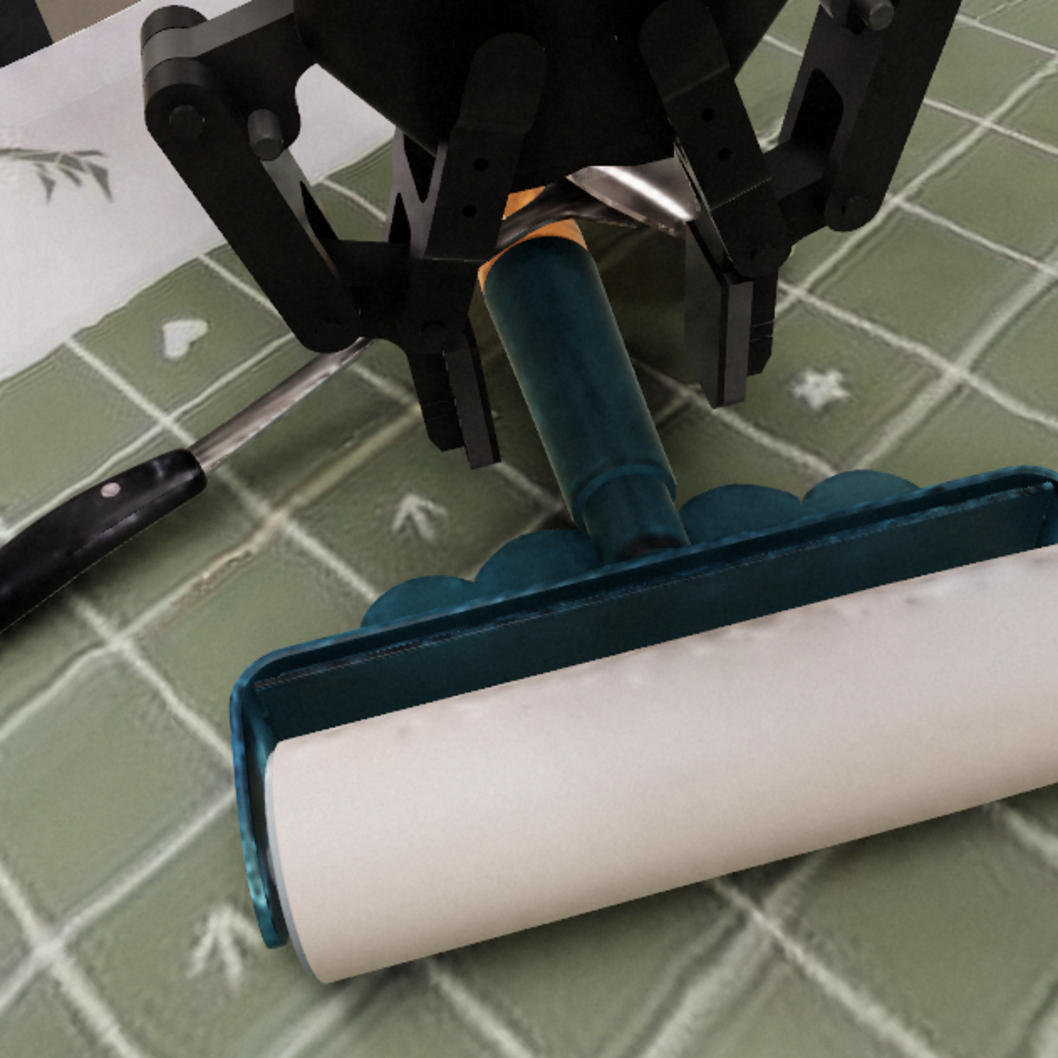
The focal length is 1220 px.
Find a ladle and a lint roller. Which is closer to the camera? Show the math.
Ladle: pixel (5, 580), depth: about 27.6 cm
Lint roller: pixel (455, 740), depth: about 21.0 cm
Compare the depths: 21.0 < 27.6
Closer to the camera: lint roller
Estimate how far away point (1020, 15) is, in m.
0.420
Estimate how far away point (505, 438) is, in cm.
31.3
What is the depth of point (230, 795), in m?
0.255
